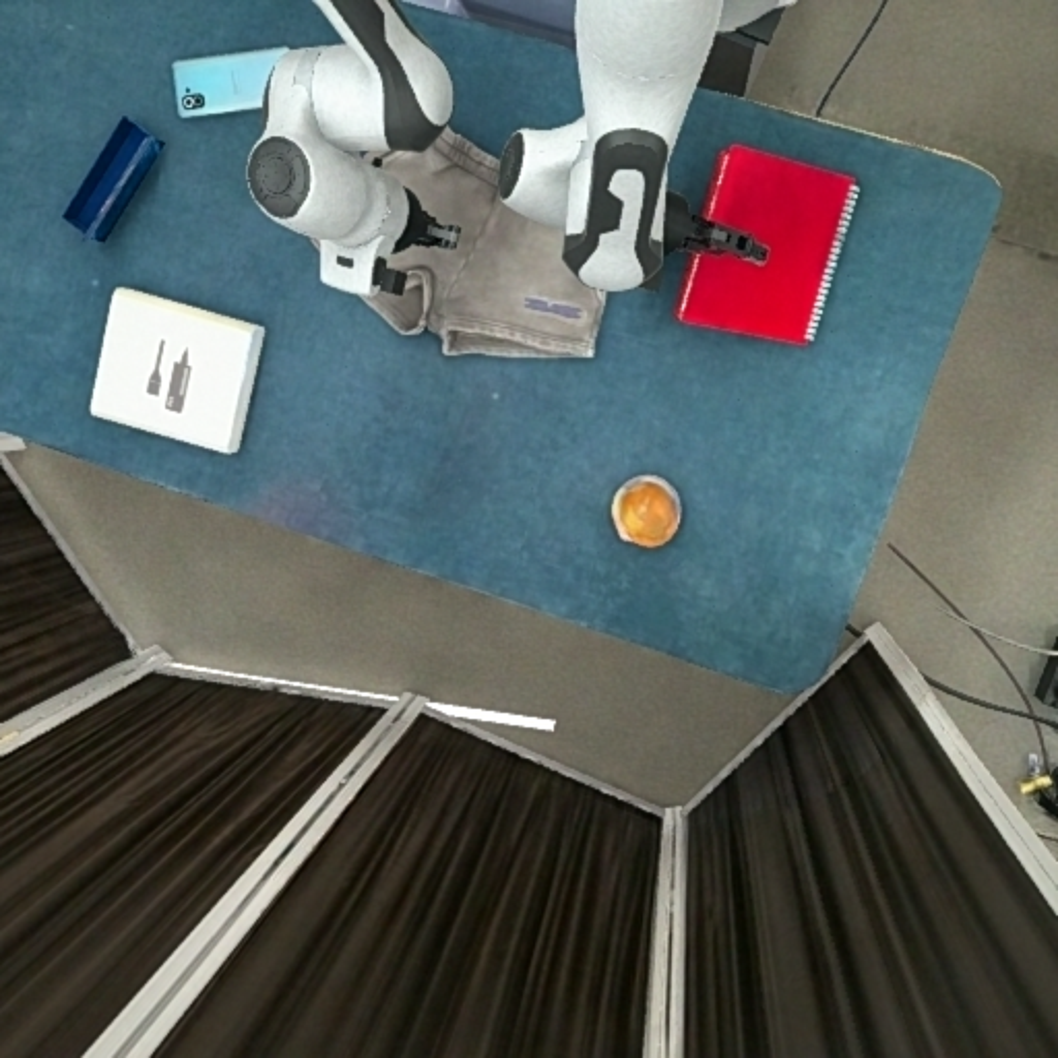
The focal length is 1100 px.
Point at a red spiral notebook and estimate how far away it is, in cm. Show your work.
Position in the image: (808, 213)
Endpoints: (743, 332), (792, 161)
Size in the image = √((792 − 743)² + (332 − 161)²) = 178 px
Physical size ≈ 21.1 cm
Depth = focal length × physical size ÷ size in the image = 1100 × 21.1 ÷ 178 = 130.4 cm
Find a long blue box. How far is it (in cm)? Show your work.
Position in the image: (112, 199)
Endpoints: (82, 231), (145, 128)
Size in the image = √((145 − 82)² + (231 − 128)²) = 121 px
Physical size ≈ 16.6 cm
Depth = focal length × physical size ÷ size in the image = 1100 × 16.6 ÷ 121 = 150.9 cm
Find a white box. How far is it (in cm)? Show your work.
Position in the image: (182, 391)
Endpoints: (101, 349), (251, 392)
Size in the image = √((251 − 101)² + (392 − 349)²) = 156 px
Physical size ≈ 20.8 cm
Depth = focal length × physical size ÷ size in the image = 1100 × 20.8 ÷ 156 = 146.7 cm
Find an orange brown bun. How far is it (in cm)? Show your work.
Position in the image: (639, 521)
Endpoints: (645, 475), (645, 545)
Size in the image = 545 − 475 = 70 px
Physical size ≈ 9.2 cm
Depth = focal length × physical size ÷ size in the image = 1100 × 9.2 ÷ 70 = 144.6 cm
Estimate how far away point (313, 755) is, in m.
1.92
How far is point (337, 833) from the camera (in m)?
1.66
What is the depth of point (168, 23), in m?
1.45
